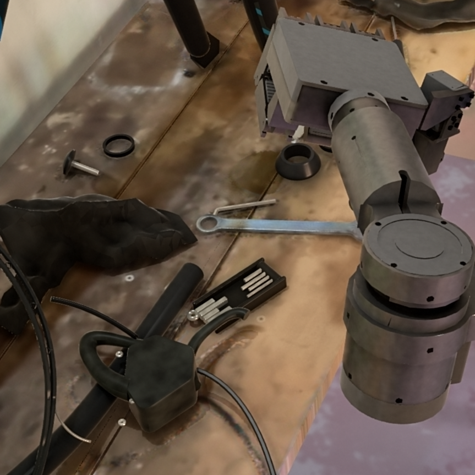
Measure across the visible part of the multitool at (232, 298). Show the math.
Actual size ≈ 8.5 cm
Opposite edges: (201, 319), (276, 271)
Apparent size = √((276 − 201)² + (319 − 271)²) = 89 px
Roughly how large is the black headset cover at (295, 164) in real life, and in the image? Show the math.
Actual size ≈ 4.4 cm
Opposite edges: (283, 177), (312, 148)
Apparent size = √((312 − 283)² + (177 − 148)²) = 41 px
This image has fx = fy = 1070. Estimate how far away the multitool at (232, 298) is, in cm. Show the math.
Distance = focal length × actual size ÷ apparent size = 1070 × 8.5 ÷ 89 = 102.2 cm
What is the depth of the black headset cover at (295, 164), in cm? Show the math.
Distance = focal length × actual size ÷ apparent size = 1070 × 4.4 ÷ 41 = 114.8 cm
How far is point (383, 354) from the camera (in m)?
0.590
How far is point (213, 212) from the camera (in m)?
1.075
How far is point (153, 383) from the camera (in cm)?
87.1
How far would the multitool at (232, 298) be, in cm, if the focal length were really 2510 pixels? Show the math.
Distance = focal length × actual size ÷ apparent size = 2510 × 8.5 ÷ 89 = 239.7 cm
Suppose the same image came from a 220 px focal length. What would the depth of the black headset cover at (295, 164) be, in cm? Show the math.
Distance = focal length × actual size ÷ apparent size = 220 × 4.4 ÷ 41 = 23.6 cm
